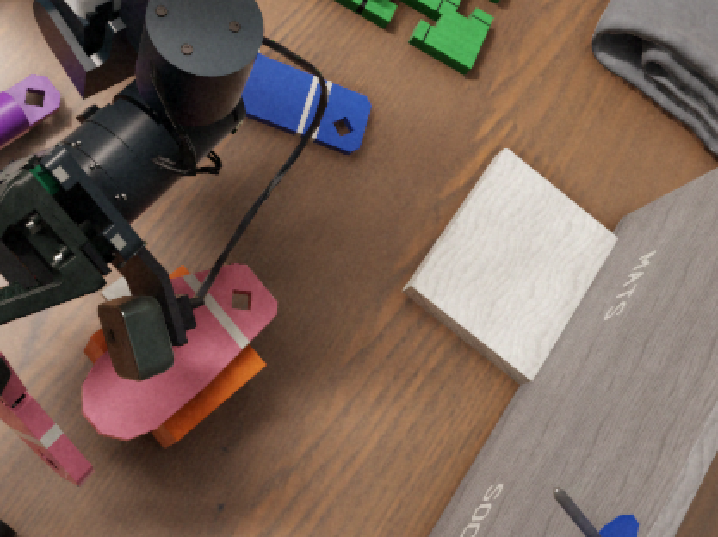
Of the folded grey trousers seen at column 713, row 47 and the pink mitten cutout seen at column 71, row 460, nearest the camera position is the pink mitten cutout.
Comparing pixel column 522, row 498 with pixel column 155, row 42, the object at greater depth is pixel column 522, row 498.
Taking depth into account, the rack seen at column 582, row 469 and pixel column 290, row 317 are 25.1cm apart.
